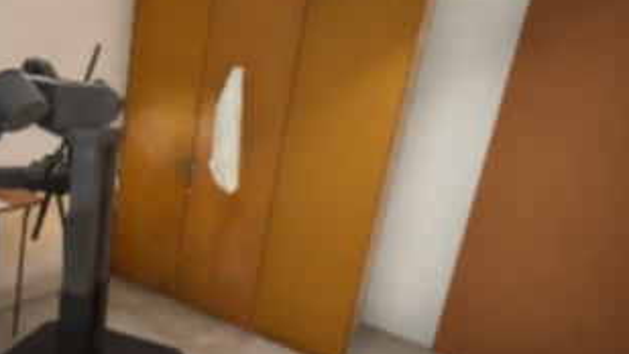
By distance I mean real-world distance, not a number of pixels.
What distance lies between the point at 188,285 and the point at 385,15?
67.27 inches

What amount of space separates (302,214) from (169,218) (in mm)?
788

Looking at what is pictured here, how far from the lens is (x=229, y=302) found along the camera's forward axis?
2.238 m

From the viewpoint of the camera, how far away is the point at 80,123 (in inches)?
43.29

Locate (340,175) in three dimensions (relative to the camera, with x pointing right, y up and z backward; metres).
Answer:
(0.086, 0.005, -1.993)

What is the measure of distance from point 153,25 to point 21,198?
1.191 m

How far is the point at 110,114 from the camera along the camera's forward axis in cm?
130.0

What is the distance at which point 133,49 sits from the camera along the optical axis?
7.250 feet

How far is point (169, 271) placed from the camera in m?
2.323

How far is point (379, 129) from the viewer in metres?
1.923

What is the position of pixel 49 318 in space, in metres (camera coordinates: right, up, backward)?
(-1.340, -0.710, -1.890)

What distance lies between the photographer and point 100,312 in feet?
4.098

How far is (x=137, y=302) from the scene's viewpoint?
2.231 meters

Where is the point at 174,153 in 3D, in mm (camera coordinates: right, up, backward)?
(-805, 130, -2220)

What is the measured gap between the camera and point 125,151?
7.573 ft
